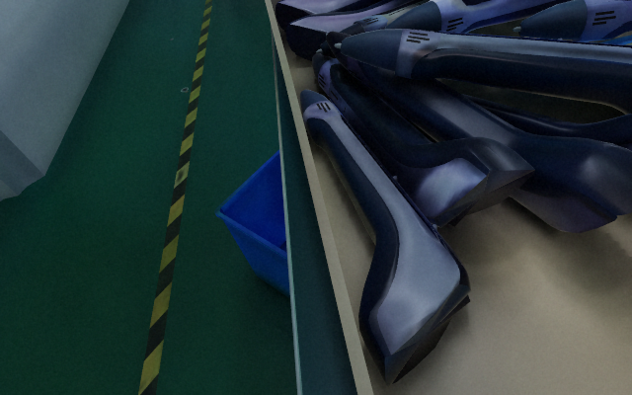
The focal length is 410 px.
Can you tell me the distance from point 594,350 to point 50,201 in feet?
5.659

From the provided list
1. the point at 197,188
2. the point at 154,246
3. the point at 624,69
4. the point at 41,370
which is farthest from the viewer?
the point at 197,188

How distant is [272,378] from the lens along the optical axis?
0.924 metres

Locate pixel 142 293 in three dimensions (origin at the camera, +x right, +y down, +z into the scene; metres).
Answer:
(-0.484, 0.269, 1.149)

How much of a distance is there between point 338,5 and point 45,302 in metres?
1.271

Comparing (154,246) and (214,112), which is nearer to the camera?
(154,246)

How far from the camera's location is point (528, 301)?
0.162 metres

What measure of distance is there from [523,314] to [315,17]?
0.787ft

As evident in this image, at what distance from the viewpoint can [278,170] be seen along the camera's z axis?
103.3 centimetres

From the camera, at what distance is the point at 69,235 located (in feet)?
4.474

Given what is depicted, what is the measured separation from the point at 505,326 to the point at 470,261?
0.100 feet

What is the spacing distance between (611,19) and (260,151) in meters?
1.304

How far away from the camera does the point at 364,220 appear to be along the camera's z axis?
189 mm

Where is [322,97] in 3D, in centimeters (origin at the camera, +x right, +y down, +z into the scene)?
(0.4, -6.0, 24.8)

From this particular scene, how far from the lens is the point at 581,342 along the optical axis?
0.486 ft

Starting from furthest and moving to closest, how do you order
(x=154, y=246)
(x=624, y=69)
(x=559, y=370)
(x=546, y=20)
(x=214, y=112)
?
(x=214, y=112)
(x=154, y=246)
(x=546, y=20)
(x=624, y=69)
(x=559, y=370)

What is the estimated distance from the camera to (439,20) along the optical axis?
0.222 meters

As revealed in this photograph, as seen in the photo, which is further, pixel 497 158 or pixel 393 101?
pixel 393 101

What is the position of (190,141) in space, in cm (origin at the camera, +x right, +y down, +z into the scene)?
(-48.3, -21.4, 158.1)

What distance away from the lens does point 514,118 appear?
0.643ft

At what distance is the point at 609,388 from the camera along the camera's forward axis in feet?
0.450

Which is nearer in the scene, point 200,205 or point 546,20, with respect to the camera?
point 546,20

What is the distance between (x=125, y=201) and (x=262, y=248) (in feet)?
2.510
